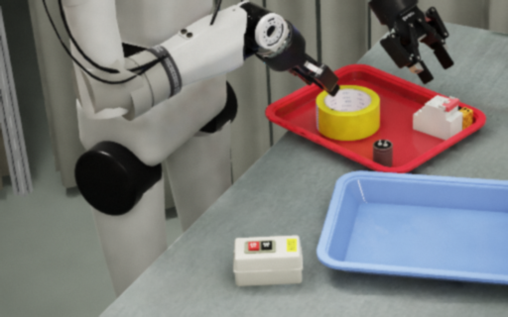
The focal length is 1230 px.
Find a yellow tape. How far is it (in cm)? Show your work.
Location: (338, 122)
Edge pixels: (316, 112), (380, 112)
Size in the image = 380 - 316 = 64 px
True size ≈ 10.8 cm
Distance from the camera = focal length × true size / size in the image = 1230 × 10.8 / 64 = 207.6 cm
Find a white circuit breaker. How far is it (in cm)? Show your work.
Location: (436, 119)
Edge pixels: (412, 117), (462, 117)
Size in the image = 462 - 412 = 50 px
True size ≈ 8.5 cm
Distance from the camera = focal length × true size / size in the image = 1230 × 8.5 / 50 = 209.1 cm
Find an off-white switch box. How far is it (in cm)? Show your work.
Location: (268, 267)
Edge pixels: (233, 262), (302, 259)
Size in the image = √((302 - 233)² + (262 - 259)²) = 69 px
True size ≈ 9.9 cm
Distance from the camera = focal length × true size / size in the image = 1230 × 9.9 / 69 = 176.5 cm
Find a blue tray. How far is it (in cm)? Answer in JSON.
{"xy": [447, 220], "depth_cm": 187.8}
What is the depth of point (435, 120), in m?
2.08
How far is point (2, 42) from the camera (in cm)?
317.2
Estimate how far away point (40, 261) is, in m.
3.14
